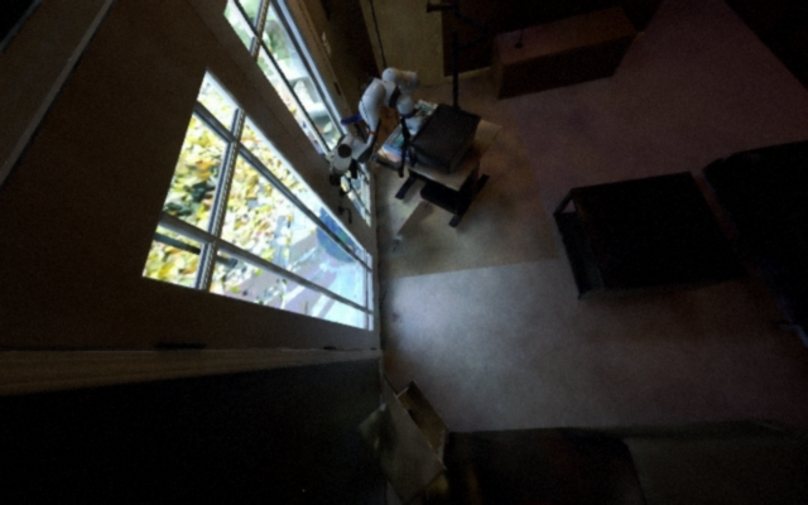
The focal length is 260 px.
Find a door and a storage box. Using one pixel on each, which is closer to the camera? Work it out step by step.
Door: pixel (99, 235), depth ≈ 46.5 cm
Storage box: pixel (434, 163), depth ≈ 179.9 cm
Compare the depths: 46.5 < 179.9
Closer to the camera: door
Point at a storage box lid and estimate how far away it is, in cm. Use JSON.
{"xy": [433, 142], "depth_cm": 173.0}
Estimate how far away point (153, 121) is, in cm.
58.5
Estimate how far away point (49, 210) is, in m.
0.41
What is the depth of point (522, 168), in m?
2.55
